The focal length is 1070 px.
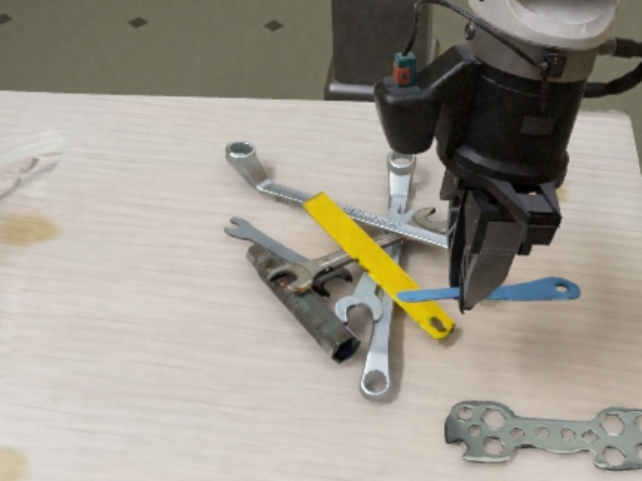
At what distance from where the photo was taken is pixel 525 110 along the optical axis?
0.58m

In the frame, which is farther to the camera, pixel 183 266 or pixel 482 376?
pixel 183 266

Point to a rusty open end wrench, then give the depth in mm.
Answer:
(312,267), 773 mm

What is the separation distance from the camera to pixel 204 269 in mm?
813

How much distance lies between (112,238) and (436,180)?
0.26 m

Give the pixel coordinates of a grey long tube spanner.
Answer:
(345,340)

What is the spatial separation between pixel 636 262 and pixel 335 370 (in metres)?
0.25

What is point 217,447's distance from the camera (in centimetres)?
69.7

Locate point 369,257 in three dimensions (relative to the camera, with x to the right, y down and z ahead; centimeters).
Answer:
(3.5, 1.2, 78.2)

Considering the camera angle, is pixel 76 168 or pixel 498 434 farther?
pixel 76 168

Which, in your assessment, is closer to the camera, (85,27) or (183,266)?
(183,266)

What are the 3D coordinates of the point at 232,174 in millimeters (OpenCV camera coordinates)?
(-72, -54, 890)

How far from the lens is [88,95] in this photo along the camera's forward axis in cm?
97.2

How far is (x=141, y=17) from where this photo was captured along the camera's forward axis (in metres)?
2.40

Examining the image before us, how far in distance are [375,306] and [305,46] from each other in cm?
161.4

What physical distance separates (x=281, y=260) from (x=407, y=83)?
0.24 meters

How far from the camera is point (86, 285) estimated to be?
2.641ft

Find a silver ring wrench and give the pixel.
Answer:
[247, 167]

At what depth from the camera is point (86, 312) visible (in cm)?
78.6

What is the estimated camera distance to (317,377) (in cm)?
73.5

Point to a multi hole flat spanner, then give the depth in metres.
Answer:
[508, 444], 0.684 metres
